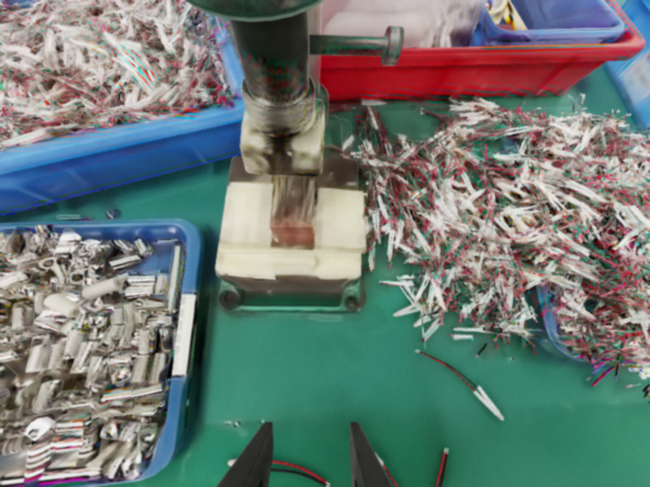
the red tray near <509, 68> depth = 232 millimetres
the surface at <150, 428> ↔ the red tray near <509, 68> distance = 421 millimetres
closer: the surface at <150, 428> or the surface at <440, 194> = the surface at <150, 428>
point-to-point distance the surface at <472, 62>–the surface at <38, 142> = 342 millimetres
distance the surface at <440, 194> to the surface at <128, 148> = 248 millimetres
the surface at <138, 222> z distance from camera = 175 millimetres
lens-to-surface at <18, 158> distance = 142 millimetres
